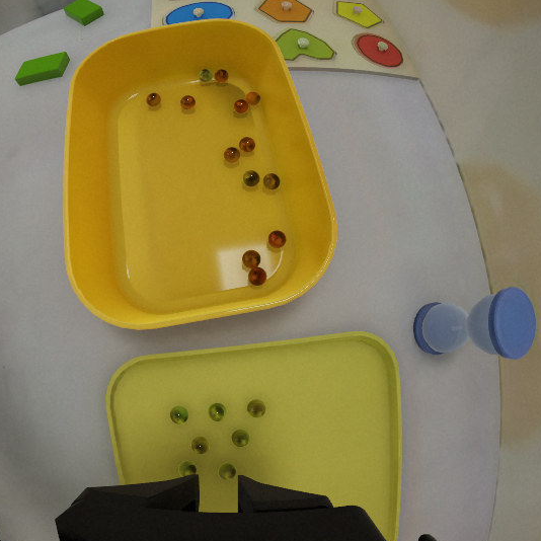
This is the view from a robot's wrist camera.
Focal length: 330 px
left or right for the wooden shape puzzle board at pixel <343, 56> right
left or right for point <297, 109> right
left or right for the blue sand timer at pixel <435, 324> right
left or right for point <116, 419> left
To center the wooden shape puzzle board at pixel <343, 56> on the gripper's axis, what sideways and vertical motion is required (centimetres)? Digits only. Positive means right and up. 11.6, 34.1
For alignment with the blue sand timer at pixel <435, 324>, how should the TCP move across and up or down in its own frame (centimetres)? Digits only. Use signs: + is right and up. 15.0, 7.4
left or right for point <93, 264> left
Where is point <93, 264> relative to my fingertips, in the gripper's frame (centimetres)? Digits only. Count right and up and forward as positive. -8.3, 11.3, 5.5
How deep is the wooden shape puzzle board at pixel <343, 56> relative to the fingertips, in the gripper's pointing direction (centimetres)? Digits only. 9.8
